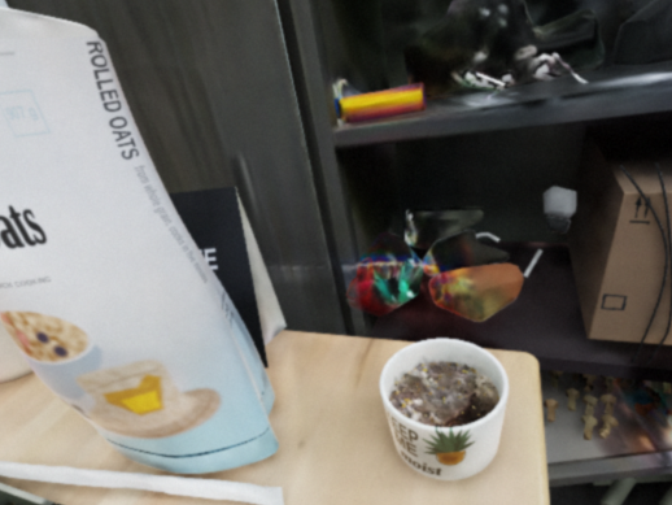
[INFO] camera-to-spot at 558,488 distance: 1130 mm.
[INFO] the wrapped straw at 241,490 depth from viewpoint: 272 mm.
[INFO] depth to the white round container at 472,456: 248 mm.
